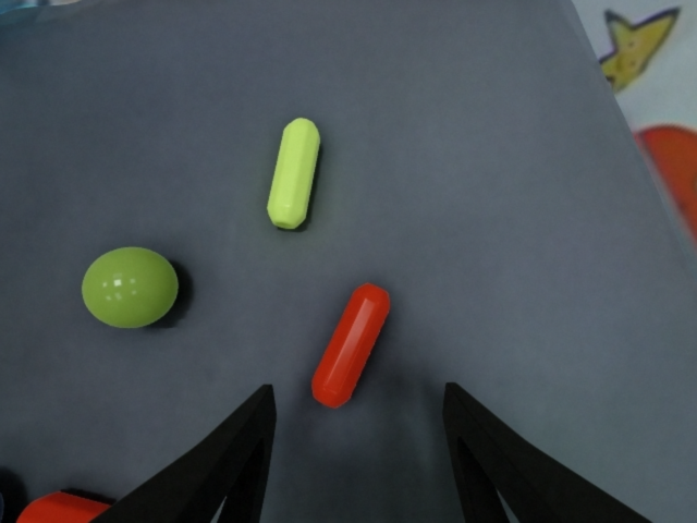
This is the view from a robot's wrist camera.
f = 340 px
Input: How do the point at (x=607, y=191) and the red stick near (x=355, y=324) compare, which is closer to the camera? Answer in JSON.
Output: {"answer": "red stick near (x=355, y=324)"}
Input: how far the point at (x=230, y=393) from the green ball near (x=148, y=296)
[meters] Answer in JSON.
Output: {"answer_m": 0.057}
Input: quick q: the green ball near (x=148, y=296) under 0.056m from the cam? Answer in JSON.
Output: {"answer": false}
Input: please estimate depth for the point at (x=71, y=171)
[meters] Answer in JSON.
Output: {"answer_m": 0.179}
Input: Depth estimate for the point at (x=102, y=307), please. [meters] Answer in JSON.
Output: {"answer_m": 0.132}
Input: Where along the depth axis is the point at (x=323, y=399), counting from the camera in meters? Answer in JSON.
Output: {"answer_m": 0.139}
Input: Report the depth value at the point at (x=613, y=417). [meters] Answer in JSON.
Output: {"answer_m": 0.151}
